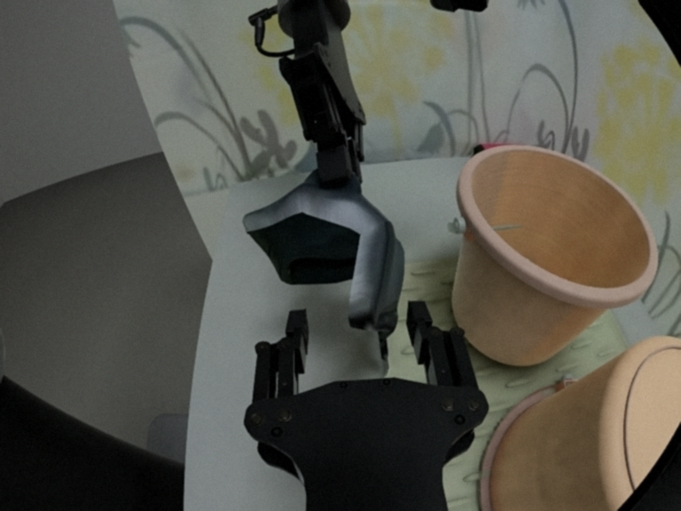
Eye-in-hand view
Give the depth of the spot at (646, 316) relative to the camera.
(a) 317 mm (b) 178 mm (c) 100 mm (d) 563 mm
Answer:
(a)
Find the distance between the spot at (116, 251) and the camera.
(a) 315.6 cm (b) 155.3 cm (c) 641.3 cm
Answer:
(b)
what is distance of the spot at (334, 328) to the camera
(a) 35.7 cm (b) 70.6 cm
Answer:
(a)
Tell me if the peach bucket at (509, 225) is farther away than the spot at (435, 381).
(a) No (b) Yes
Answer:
(b)
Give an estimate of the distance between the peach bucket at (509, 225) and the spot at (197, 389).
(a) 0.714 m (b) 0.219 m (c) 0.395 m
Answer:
(c)
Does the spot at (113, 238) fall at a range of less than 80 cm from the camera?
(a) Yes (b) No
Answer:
(b)
